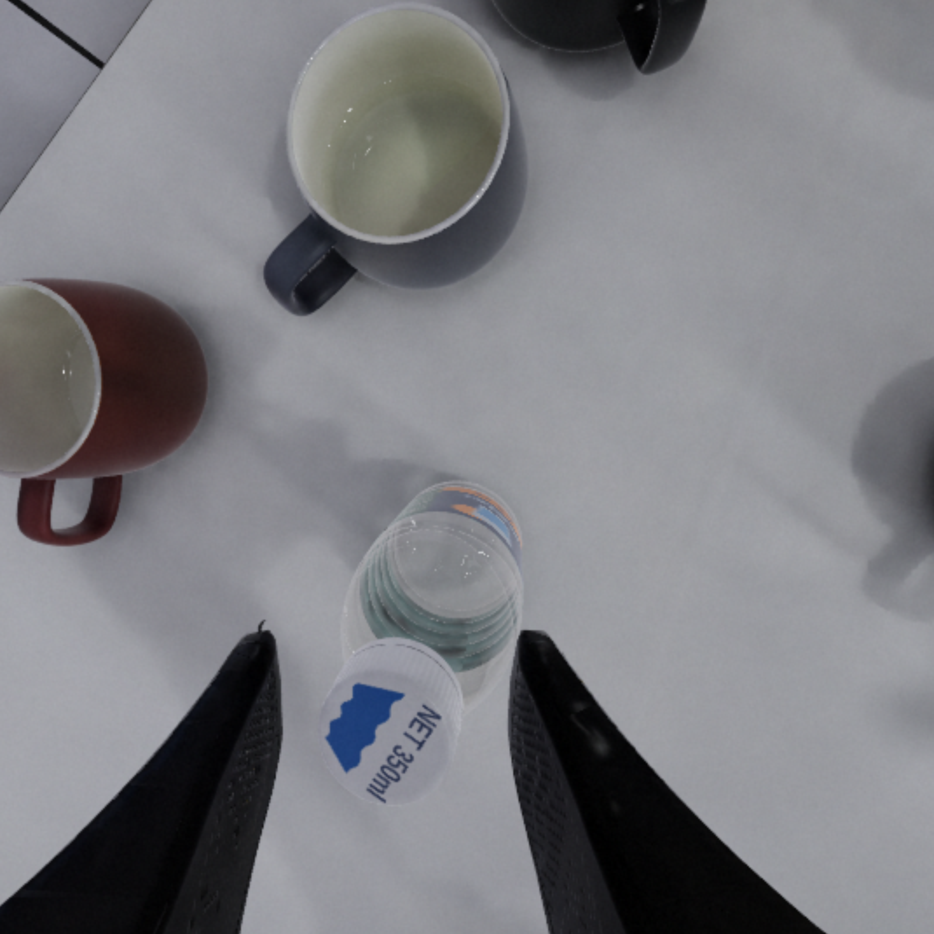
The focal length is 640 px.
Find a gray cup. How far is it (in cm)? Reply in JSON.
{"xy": [426, 196], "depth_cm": 27.4}
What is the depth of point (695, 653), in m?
0.293
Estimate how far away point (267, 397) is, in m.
0.324
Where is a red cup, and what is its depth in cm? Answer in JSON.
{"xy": [54, 351], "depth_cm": 32.9}
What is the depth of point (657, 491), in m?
0.291
